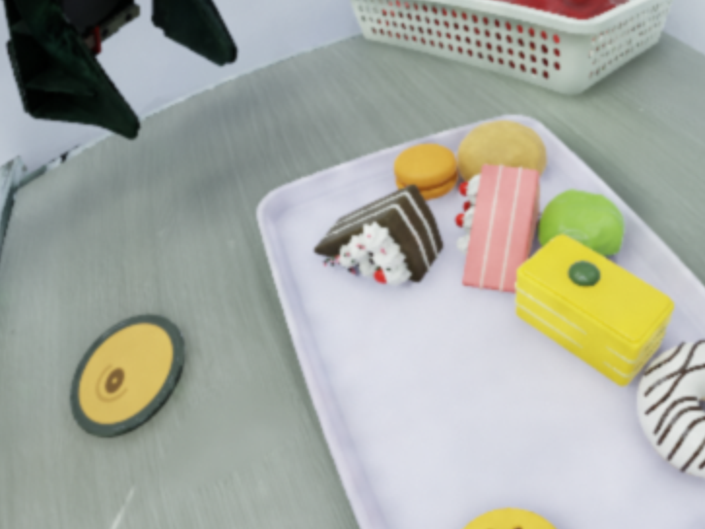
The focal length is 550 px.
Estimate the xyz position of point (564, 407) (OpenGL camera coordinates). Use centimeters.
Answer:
(9.5, -6.4, -22.7)

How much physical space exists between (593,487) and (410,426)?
0.282ft

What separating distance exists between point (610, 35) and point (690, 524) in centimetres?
38.3

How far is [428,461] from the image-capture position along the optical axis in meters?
0.23

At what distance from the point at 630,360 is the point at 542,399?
4.5 cm

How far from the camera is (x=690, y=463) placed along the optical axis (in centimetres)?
17.5

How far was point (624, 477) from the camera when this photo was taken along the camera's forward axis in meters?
0.20

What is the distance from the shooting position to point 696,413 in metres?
0.18

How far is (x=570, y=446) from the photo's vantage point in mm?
213

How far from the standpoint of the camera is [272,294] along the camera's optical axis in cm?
32.1

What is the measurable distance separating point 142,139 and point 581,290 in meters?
0.45

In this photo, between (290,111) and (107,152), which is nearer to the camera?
(290,111)

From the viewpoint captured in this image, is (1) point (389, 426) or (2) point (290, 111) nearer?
(1) point (389, 426)

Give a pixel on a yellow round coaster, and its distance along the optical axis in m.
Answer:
[109,368], 0.309 m

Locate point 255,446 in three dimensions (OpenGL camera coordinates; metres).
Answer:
(-0.049, -0.085, -0.253)

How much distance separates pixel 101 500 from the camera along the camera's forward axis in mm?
252

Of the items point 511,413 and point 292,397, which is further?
point 292,397

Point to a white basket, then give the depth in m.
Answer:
(571, 30), 0.362 m

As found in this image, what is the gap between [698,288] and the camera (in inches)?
9.38
